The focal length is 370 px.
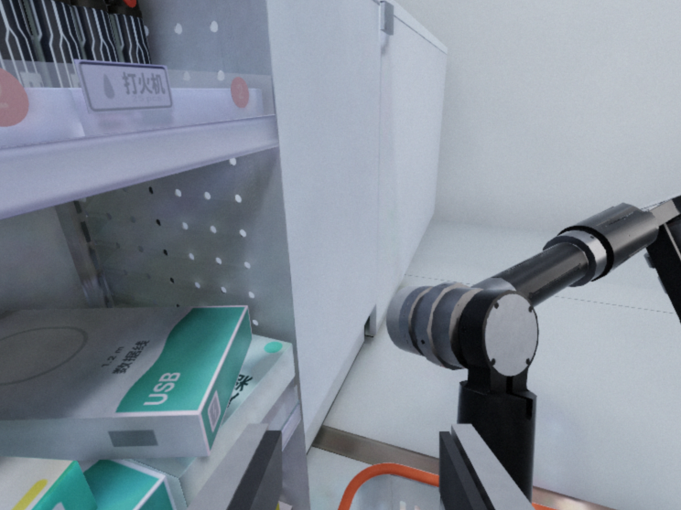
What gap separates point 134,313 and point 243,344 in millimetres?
81

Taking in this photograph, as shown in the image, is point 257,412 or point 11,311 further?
point 11,311

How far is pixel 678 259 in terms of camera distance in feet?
1.228

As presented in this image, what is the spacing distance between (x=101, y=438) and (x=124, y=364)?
4.1cm

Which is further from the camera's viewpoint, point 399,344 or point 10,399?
point 399,344

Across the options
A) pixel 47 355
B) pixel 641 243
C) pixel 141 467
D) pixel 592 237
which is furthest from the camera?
pixel 641 243

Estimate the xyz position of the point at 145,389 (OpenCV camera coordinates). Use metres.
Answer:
(-0.101, 0.071, 0.200)

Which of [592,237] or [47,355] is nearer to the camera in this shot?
[47,355]

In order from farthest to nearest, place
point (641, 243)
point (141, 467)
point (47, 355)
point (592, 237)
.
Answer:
point (641, 243), point (592, 237), point (47, 355), point (141, 467)

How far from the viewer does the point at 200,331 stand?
0.246 m

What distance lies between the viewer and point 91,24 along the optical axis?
197 millimetres

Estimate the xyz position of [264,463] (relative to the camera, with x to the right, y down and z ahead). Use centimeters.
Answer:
(-1.3, 3.5, 6.3)

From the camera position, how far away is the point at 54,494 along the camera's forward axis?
152 mm

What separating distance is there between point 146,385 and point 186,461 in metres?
0.044

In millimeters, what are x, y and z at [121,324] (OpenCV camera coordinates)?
(-146, 47, 257)

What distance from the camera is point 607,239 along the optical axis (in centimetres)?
30.4

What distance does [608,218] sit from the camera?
327 mm

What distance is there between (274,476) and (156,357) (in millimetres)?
184

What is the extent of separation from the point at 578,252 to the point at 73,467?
0.348 m

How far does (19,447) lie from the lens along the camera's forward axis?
7.60 inches

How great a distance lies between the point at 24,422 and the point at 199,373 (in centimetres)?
7.9

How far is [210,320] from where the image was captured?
25.8 cm

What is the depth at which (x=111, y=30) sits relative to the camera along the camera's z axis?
0.682 feet
